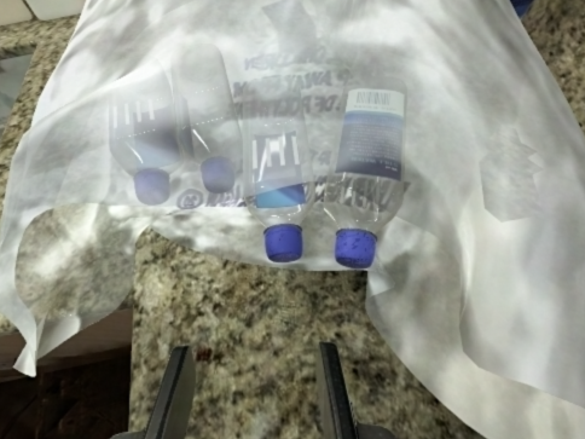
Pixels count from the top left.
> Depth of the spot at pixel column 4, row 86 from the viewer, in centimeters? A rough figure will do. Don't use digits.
forty-six centimetres
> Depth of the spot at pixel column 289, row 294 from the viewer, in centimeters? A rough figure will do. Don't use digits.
twenty-four centimetres
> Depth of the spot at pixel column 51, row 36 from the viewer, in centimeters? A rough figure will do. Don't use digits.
forty-one centimetres
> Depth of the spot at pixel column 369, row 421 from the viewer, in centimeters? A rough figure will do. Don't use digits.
twenty centimetres
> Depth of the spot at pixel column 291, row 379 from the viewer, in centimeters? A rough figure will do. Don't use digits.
twenty-one centimetres
